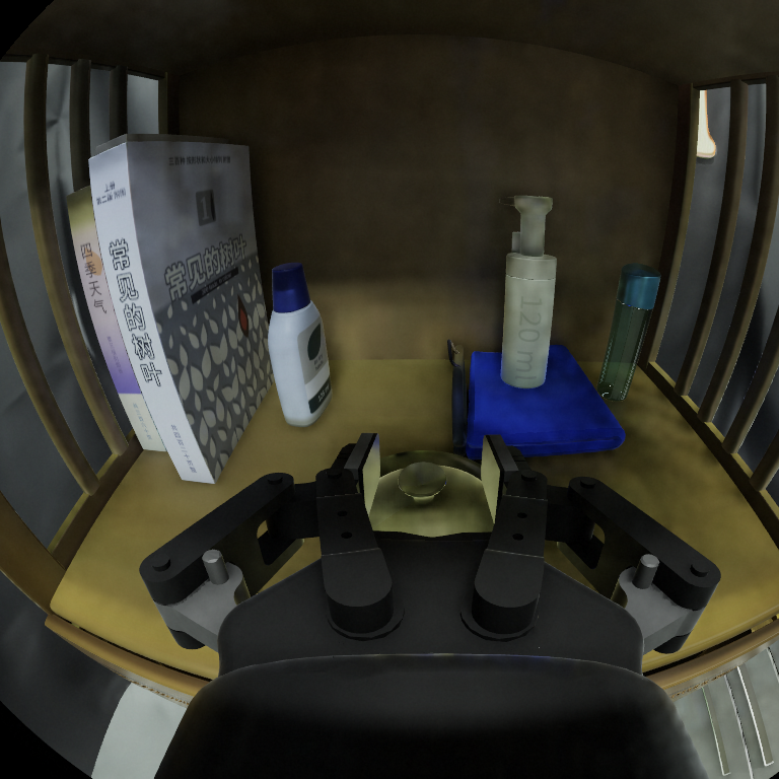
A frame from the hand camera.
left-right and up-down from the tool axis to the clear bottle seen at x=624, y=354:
7.4 in to the right, 0.7 in up.
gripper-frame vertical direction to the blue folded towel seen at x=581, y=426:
Down.
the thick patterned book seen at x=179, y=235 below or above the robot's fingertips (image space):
Above.
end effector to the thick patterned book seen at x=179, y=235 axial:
2.7 in.
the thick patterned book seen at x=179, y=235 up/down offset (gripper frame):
4.6 in up.
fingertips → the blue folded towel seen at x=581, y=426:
7.0 in.
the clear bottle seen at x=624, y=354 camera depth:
12.9 in.
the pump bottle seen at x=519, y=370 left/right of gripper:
Right.
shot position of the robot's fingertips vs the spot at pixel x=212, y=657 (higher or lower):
Higher.
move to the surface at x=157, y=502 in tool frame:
8.4 in to the left, 3.0 in down, 2.3 in forward.
